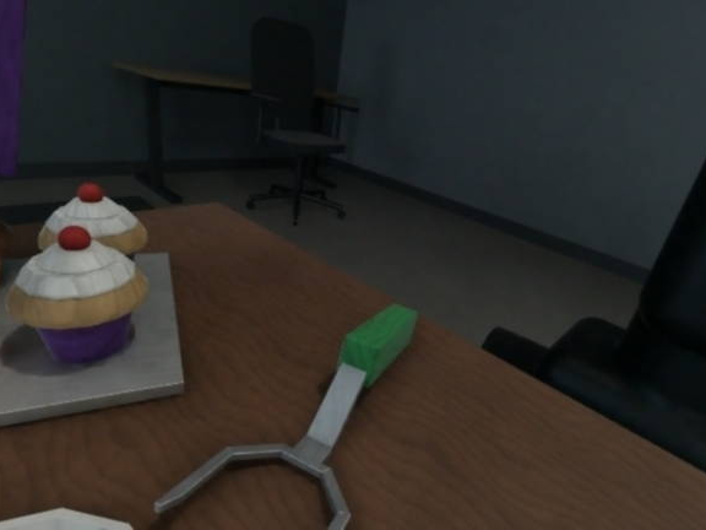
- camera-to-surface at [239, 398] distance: 17.8 centimetres.
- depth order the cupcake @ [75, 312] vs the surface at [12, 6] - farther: The surface at [12, 6].
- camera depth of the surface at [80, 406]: 15.8 centimetres.
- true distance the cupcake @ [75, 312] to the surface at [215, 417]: 6.6 centimetres.
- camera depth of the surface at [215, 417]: 16.7 centimetres.
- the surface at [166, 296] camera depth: 23.0 centimetres.
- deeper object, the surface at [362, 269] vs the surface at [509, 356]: The surface at [362, 269].
